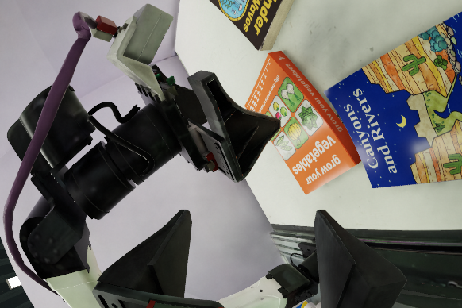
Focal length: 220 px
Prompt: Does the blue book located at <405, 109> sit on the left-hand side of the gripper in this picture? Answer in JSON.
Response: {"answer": false}

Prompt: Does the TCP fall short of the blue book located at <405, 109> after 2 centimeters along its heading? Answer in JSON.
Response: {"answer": true}

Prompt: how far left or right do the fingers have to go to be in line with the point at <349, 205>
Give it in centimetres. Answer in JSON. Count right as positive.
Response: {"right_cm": 15.5}

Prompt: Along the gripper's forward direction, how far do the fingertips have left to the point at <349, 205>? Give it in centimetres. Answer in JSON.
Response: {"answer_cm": 16.1}

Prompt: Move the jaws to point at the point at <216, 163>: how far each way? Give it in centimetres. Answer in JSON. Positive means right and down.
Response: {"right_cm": -3.6, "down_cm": -2.8}

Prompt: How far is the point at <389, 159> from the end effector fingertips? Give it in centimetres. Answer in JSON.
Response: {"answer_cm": 16.2}

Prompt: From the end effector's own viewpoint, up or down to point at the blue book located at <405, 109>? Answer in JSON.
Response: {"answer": "up"}

